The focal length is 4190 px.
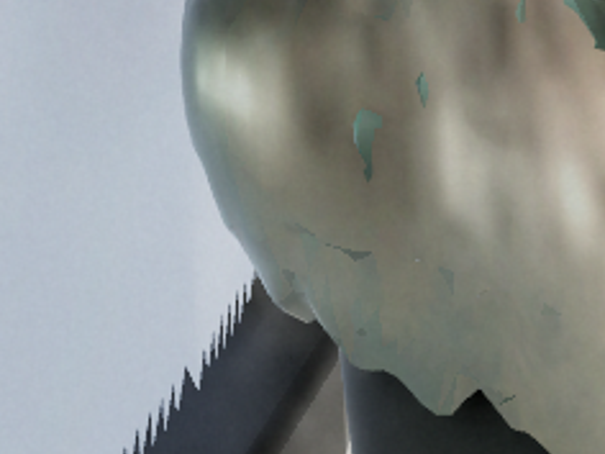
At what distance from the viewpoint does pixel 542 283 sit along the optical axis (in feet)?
2.217

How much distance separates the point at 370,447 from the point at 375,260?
0.060 m

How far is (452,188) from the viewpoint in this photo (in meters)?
0.689

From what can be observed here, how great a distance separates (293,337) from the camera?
2.865 ft

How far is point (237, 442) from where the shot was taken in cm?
81.5

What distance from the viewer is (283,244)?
728 mm

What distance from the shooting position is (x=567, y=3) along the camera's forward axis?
0.657 metres

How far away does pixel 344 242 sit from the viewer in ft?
2.337

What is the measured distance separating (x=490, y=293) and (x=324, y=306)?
0.049 m

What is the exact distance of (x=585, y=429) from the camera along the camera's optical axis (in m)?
0.684

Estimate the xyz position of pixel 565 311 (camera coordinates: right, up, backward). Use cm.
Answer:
(4.2, -1.4, -67.3)

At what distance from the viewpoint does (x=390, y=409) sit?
744 millimetres

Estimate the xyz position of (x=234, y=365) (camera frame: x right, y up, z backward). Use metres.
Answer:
(-0.014, -0.028, -0.858)

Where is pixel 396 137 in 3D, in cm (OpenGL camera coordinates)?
(1.6, 1.5, -69.6)
